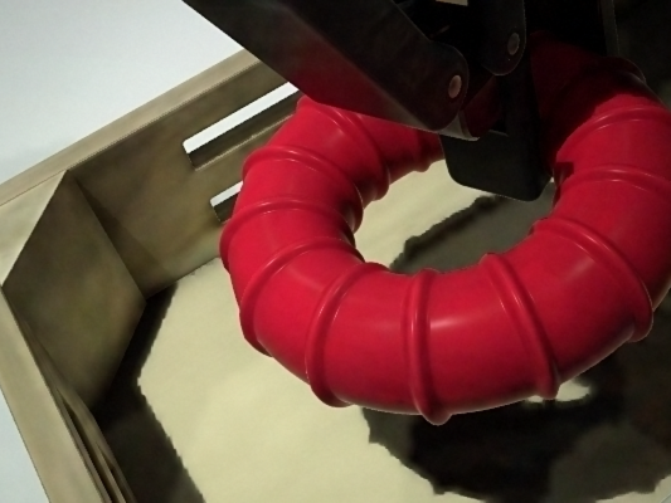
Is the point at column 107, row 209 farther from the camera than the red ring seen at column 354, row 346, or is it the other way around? The point at column 107, row 209, it's more distant.
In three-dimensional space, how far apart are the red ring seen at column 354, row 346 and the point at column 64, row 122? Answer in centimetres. roughly 22.5 centimetres
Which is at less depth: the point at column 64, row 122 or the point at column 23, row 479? The point at column 23, row 479, it seems.
